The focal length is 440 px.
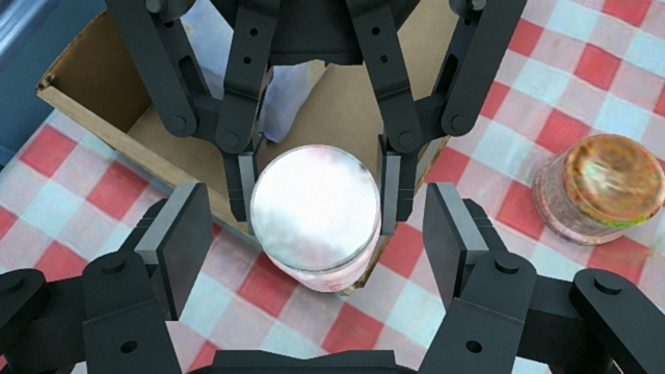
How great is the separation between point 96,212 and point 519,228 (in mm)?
366

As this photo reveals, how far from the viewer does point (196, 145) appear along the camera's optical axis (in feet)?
1.308

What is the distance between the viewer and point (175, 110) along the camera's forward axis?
0.154 m

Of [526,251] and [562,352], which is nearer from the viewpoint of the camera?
[562,352]

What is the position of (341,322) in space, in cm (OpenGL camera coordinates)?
(0.7, -10.9, -35.3)

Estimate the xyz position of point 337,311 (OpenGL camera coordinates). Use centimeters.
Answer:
(0.4, -10.0, -35.5)

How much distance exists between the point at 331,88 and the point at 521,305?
351 mm

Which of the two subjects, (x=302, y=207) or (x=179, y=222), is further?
(x=302, y=207)

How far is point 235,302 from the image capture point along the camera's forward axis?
0.359 meters

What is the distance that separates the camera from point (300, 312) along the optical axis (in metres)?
0.356

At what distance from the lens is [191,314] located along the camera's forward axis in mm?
358

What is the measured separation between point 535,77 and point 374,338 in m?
0.281

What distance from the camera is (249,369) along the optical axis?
72 mm

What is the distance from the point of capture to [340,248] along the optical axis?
139mm

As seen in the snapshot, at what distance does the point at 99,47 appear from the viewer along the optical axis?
13.18 inches

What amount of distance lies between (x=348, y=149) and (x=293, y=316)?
15.1 centimetres

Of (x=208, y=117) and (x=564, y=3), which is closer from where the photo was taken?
(x=208, y=117)

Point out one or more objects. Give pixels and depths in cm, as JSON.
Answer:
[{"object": "jar", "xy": [558, 217], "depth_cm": 35.8}]
